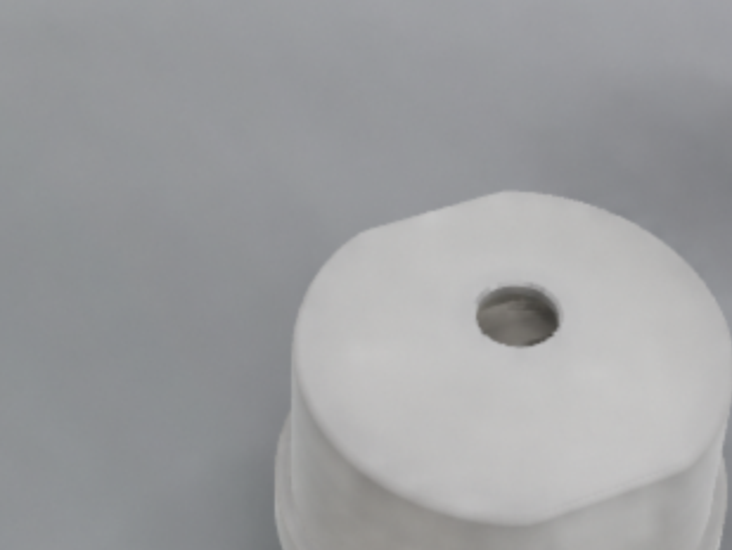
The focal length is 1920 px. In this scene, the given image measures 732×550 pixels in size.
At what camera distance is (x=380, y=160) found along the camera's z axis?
1.000 ft

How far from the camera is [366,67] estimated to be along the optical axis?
32.0cm

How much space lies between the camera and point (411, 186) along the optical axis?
30.1 centimetres

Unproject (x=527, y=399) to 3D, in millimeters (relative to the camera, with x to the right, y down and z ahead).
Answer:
(16, 12, 187)

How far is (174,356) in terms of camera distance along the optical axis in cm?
27.6

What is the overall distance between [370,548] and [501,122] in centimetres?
13.1

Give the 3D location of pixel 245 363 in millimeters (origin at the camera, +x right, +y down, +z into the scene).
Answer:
(-17, 13, 275)

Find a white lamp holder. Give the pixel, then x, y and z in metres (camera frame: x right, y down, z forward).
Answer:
(576, 522), at (0.020, 0.024, 0.185)

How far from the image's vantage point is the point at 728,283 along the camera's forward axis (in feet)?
0.942

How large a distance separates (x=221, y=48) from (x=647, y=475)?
158 mm

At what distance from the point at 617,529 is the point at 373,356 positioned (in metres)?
0.030

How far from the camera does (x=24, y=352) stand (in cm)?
27.6

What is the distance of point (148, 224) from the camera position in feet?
0.965

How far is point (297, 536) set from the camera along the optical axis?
0.205 meters
